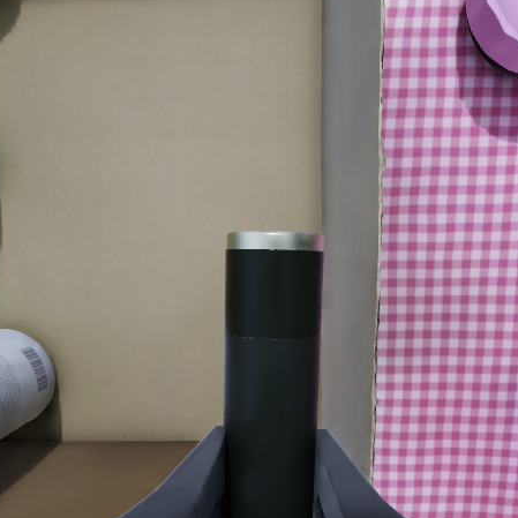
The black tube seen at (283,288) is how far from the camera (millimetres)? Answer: 93 millimetres
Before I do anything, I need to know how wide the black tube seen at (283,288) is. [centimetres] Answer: 2.0 centimetres
